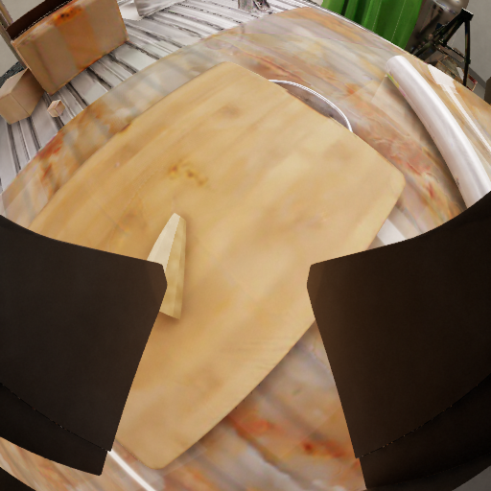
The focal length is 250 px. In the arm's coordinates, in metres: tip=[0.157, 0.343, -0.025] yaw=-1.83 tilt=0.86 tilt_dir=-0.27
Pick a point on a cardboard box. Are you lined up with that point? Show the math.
Cardboard box: at (72, 49)
Where the gripper would land, going straight down: (238, 290)
Error right in the image: about -0.246 m
Error up in the image: about 0.319 m
Image right, in the arm's axes = (cos(yaw), sin(yaw)) = (cos(-1.83), sin(-1.83)) = (-0.256, -0.967)
Image up, in the arm's axes = (-sin(yaw), cos(yaw)) = (0.967, -0.256)
Move = error right * image right + error up * image up = -0.246 * (-0.256, -0.967) + 0.319 * (0.967, -0.256) = (0.371, 0.156) m
New position = tip + move = (0.157, 0.343) + (0.371, 0.156) = (0.528, 0.499) m
Distance to move = sqrt(0.371^2 + 0.156^2) = 0.402 m
Lined up (within 0.02 m)? 0.402 >= 0.02, so no
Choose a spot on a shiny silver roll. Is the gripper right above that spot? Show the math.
Shiny silver roll: at (442, 134)
Where the gripper would land, going straight down: (238, 290)
Error right in the image: about 0.229 m
Error up in the image: about 0.159 m
Image right, in the arm's axes = (cos(yaw), sin(yaw)) = (cos(-1.83), sin(-1.83)) = (-0.256, -0.967)
Image up, in the arm's axes = (-sin(yaw), cos(yaw)) = (0.967, -0.256)
Move = error right * image right + error up * image up = 0.229 * (-0.256, -0.967) + 0.159 * (0.967, -0.256) = (0.095, -0.262) m
New position = tip + move = (0.157, 0.343) + (0.095, -0.262) = (0.252, 0.081) m
Distance to move = sqrt(0.095^2 + (-0.262)^2) = 0.279 m
Lined up (within 0.02 m)? 0.279 >= 0.02, so no
